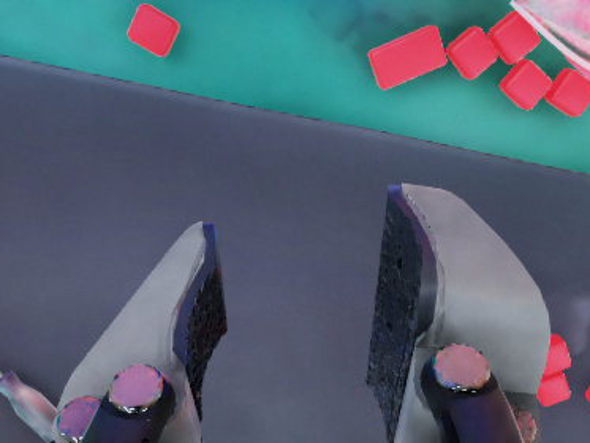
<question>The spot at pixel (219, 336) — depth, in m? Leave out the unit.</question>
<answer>0.123</answer>
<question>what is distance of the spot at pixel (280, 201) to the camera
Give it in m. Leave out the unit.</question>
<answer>0.195</answer>
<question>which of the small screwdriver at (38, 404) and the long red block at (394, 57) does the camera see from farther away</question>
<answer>small screwdriver</answer>
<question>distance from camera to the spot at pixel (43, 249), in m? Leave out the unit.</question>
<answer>0.199</answer>
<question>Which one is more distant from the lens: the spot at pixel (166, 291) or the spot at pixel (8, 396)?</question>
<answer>spot at pixel (8, 396)</answer>
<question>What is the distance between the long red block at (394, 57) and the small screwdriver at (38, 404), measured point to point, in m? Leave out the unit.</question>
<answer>0.172</answer>
